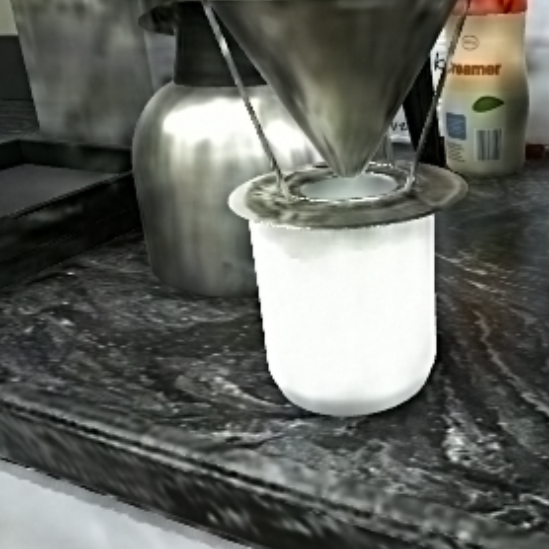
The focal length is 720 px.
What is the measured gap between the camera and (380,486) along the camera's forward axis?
26.3 cm

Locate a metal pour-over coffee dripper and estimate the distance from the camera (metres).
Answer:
(368, 46), 0.238 metres

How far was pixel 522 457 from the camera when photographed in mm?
265

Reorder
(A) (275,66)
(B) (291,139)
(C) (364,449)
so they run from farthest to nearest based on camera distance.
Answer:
(B) (291,139)
(C) (364,449)
(A) (275,66)

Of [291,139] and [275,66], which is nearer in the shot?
[275,66]

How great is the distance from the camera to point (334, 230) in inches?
10.50

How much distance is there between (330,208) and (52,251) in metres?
0.284

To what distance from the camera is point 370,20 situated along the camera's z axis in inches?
9.04

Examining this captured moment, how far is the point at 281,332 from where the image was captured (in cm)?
30.0

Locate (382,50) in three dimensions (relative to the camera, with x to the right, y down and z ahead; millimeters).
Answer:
(37, -77, 240)

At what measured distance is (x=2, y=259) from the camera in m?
0.481

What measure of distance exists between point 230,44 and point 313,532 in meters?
0.264

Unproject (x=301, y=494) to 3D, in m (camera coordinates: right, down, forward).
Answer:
(0.011, 0.081, 0.274)

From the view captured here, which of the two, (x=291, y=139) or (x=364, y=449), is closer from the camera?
(x=364, y=449)

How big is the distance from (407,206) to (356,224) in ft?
0.084

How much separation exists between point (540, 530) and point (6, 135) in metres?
0.875

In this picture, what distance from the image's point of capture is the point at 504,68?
0.567 m

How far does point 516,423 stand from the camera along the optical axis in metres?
0.284

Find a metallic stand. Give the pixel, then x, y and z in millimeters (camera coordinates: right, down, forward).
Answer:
(283, 210), at (5, -25, 278)
